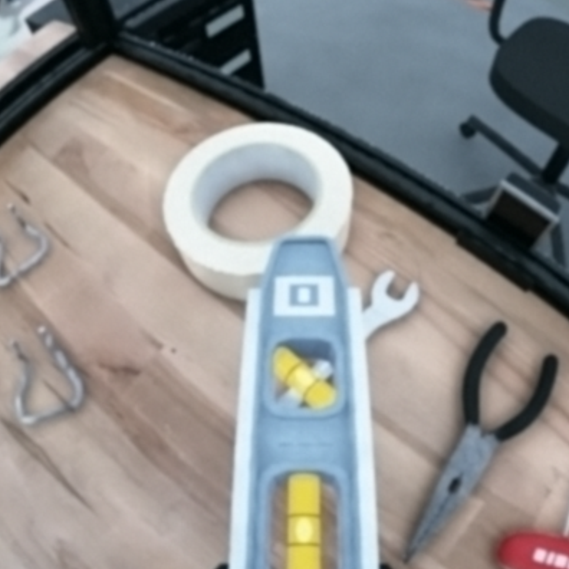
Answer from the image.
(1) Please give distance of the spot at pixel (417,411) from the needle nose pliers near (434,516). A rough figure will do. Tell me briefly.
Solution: roughly 6 centimeters
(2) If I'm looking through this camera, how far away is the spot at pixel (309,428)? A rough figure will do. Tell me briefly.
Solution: Around 14 centimeters.
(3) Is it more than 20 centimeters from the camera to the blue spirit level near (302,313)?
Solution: no
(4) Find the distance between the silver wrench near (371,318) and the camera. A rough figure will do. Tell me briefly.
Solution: Roughly 26 centimeters from the viewpoint.
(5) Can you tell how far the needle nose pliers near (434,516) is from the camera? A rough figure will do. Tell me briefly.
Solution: Depth: 21 centimeters.
